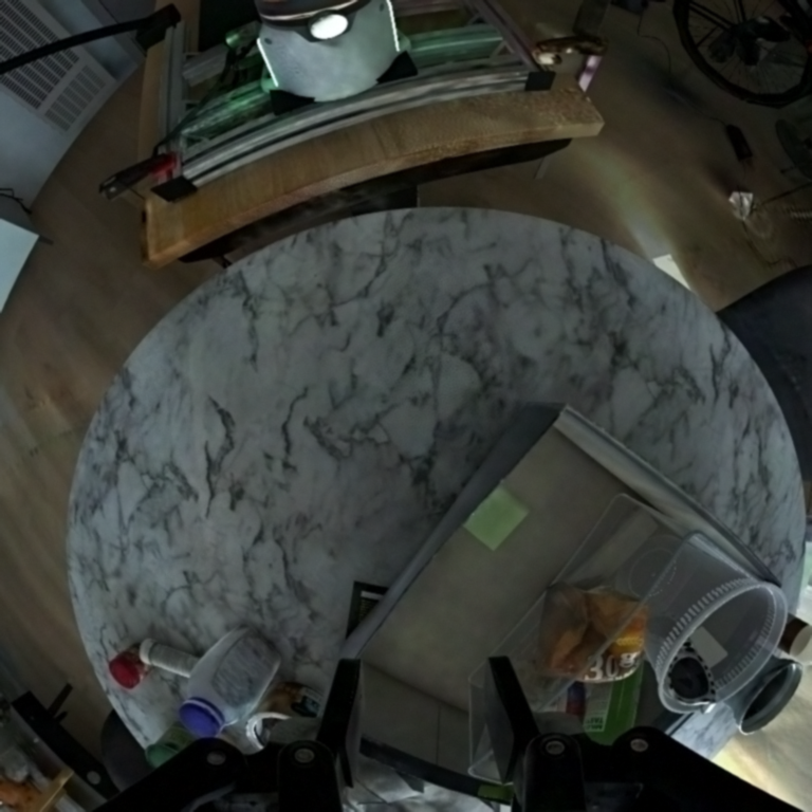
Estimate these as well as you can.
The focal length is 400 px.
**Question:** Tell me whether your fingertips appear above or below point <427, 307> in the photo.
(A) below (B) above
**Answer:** (A) below

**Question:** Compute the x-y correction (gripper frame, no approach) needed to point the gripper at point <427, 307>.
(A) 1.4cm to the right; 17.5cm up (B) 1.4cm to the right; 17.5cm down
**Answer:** (A) 1.4cm to the right; 17.5cm up

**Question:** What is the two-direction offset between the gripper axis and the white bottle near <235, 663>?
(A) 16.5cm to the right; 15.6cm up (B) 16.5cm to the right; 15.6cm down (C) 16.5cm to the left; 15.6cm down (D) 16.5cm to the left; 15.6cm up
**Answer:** (C) 16.5cm to the left; 15.6cm down

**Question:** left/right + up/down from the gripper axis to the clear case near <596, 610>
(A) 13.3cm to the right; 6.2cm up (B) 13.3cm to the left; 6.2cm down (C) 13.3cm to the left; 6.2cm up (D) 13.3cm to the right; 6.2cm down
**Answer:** (D) 13.3cm to the right; 6.2cm down

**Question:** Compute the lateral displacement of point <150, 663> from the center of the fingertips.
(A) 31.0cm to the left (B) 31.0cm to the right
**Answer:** (A) 31.0cm to the left

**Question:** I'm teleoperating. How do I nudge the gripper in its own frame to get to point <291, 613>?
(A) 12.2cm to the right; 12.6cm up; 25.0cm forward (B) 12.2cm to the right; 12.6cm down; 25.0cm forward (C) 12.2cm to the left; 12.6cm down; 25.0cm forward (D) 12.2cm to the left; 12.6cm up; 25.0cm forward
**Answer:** (C) 12.2cm to the left; 12.6cm down; 25.0cm forward

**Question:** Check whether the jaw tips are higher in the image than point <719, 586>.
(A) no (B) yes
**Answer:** (A) no

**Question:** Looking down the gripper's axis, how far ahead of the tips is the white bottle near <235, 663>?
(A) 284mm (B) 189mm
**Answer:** (B) 189mm

